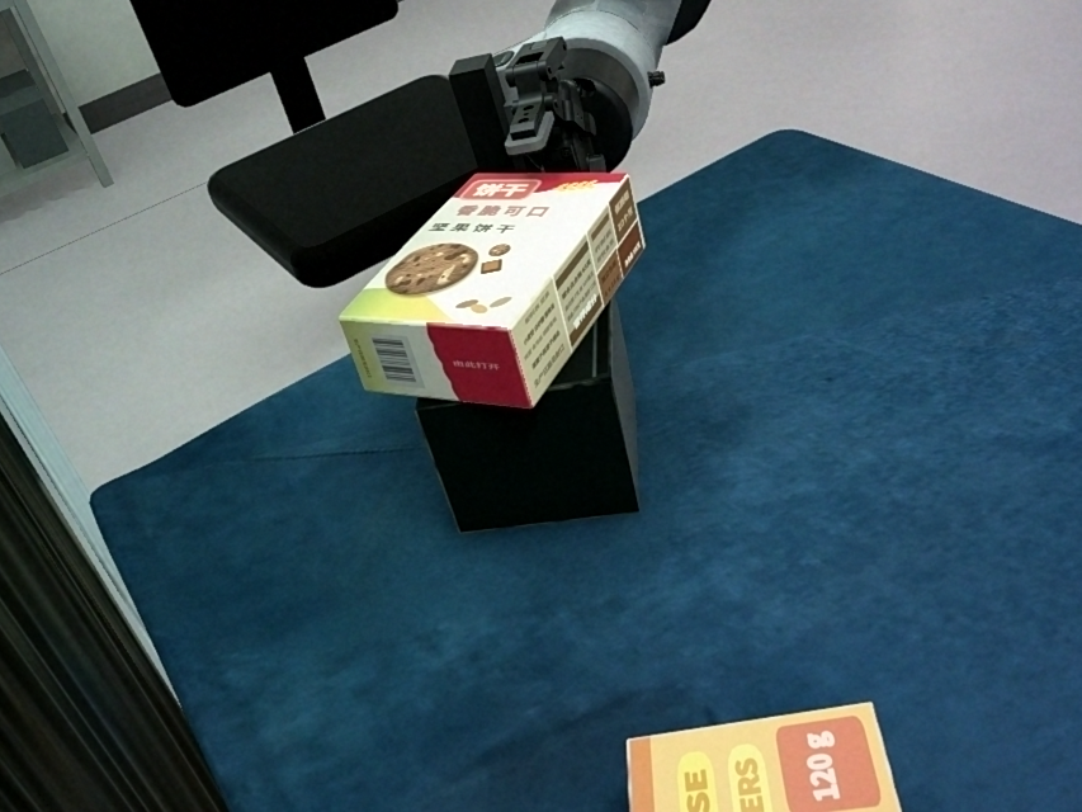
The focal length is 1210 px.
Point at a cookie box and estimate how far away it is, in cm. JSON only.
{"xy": [533, 301], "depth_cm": 57.2}
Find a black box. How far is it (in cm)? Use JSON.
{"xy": [594, 468], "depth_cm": 62.2}
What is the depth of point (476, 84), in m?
0.793
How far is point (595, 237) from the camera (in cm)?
62.2
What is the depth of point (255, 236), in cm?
171.1
